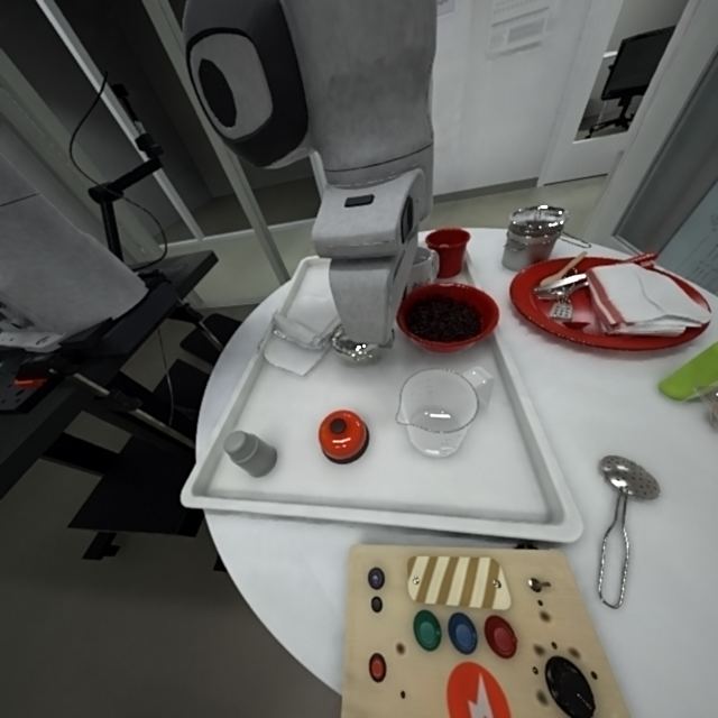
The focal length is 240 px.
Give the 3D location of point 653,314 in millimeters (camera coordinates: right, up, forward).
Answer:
(422, 64, 345)

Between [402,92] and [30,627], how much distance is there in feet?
6.02

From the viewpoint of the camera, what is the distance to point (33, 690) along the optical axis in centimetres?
77.2

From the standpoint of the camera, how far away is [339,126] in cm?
15.7

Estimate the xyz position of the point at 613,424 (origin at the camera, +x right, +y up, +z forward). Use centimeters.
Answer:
(31.4, -8.1, 29.7)

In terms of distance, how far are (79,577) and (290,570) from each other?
1.41 meters

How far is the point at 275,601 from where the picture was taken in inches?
9.78

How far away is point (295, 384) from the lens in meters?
0.43

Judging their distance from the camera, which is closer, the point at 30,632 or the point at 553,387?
the point at 553,387

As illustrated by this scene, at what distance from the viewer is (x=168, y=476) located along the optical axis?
2.833 ft

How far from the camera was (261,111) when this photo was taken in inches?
6.22

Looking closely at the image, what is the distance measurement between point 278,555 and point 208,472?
15.0cm

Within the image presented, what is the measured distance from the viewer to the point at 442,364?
0.40m

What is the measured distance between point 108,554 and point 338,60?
159.0cm

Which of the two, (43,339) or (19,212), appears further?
(43,339)

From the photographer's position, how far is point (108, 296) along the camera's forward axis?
1.103 ft

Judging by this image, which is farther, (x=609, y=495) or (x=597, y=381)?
(x=597, y=381)

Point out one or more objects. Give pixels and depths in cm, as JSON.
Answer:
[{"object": "red plate", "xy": [581, 311], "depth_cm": 42.1}, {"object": "clear measuring cup", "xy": [443, 406], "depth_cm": 33.2}, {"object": "green bottle", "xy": [674, 387], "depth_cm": 29.4}, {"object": "red trimmed white cloth", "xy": [651, 311], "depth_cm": 34.9}, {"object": "grey shaker", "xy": [246, 444], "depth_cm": 29.2}, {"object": "white napkin", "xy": [297, 347], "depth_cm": 48.4}]
